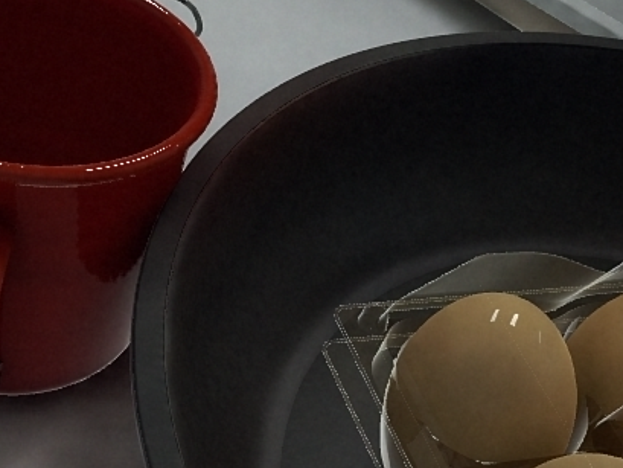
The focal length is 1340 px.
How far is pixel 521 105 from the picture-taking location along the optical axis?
1.405ft

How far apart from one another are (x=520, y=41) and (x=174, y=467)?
0.685 ft

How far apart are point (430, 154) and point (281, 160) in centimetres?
6.6

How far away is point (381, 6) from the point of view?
53.6 cm

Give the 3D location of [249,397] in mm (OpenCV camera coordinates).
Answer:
(-16, 42, 349)

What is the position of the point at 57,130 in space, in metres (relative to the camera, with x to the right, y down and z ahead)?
(-0.072, -0.029, 0.376)

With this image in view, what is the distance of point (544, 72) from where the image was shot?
42.5 centimetres

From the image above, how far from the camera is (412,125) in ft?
1.348

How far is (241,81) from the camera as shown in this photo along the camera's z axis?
1.555ft

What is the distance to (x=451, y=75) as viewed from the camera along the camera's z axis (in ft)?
1.348

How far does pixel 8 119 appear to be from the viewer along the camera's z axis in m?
0.373

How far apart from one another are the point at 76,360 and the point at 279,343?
6.0 centimetres

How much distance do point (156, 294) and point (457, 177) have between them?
0.156 metres

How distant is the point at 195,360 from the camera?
13.01 inches
